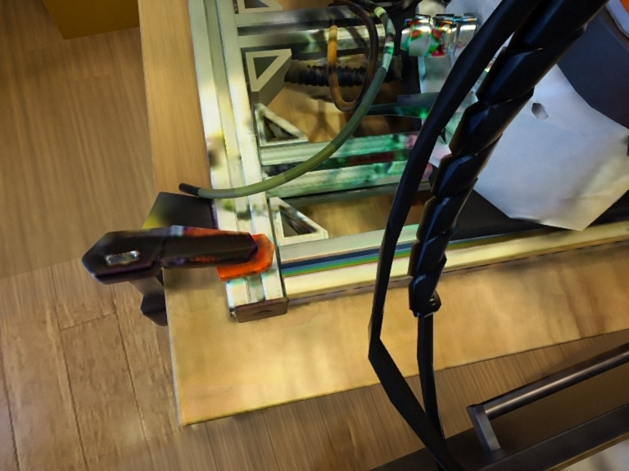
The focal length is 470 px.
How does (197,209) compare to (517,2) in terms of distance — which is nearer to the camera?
(517,2)

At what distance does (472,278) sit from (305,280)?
144 mm

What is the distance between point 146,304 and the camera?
1.182 ft

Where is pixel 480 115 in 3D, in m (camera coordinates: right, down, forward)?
(0.036, -0.026, 0.102)

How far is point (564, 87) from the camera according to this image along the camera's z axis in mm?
252

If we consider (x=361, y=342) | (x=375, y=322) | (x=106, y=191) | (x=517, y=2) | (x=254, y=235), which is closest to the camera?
(x=517, y=2)

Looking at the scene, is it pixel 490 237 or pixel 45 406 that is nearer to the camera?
pixel 490 237

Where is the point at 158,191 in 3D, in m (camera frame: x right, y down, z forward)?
(-0.123, -0.035, 0.368)

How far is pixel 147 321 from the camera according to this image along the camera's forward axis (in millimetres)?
1195

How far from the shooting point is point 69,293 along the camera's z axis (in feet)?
3.926

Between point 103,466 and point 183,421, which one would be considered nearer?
point 183,421

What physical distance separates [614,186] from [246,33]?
29.6 centimetres

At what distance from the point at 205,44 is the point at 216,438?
100.1 cm

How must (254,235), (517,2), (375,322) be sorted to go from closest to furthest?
(517,2), (375,322), (254,235)

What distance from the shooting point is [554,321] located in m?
0.371

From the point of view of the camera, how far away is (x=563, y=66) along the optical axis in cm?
24.7

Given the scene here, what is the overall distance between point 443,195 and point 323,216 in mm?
257

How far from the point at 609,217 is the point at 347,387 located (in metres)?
0.248

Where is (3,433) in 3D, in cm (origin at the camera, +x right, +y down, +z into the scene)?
(-71.6, 45.8, 107.6)

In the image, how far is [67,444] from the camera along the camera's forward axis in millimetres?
1084

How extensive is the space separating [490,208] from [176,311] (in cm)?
23.9

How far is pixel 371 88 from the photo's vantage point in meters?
0.305

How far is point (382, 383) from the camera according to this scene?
6.12 inches
